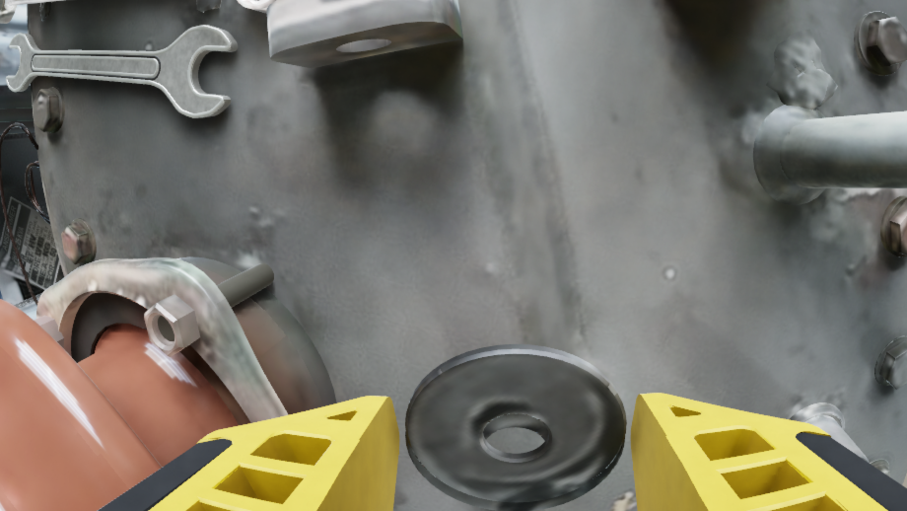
Tell me the sideways offset of the clamp nut at (174,313) relative to the end effector. Answer in a sentence.
That's 92 mm left.
What vertical offset, in the gripper frame, lies between the grey metal lug and the gripper's approach axis? Tell me briefly.
Approximately 75 mm up.
Compute the distance along the gripper's forward axis from the finger tips to the long grey pipe at (904,159). Tell me briefly.
30 mm in the pointing direction.
need the TCP aimed at the silver open end wrench, camera frame up or down? Tell me briefly.
Up in the wrist-cam view.
